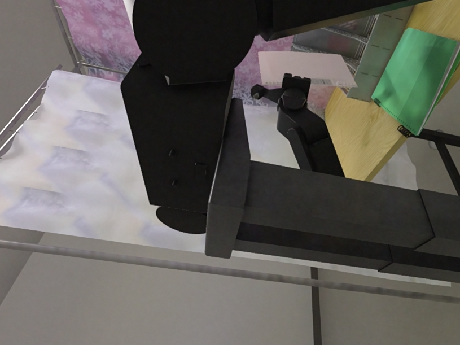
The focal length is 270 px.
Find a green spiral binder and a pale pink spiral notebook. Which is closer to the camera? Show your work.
Green spiral binder: pixel (420, 82), depth: about 64.9 cm
Pale pink spiral notebook: pixel (299, 66), depth: about 77.3 cm
Compare the depths: 64.9 < 77.3
Closer: green spiral binder
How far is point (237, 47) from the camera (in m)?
0.29
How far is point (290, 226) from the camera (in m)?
0.34
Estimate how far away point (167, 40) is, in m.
0.26
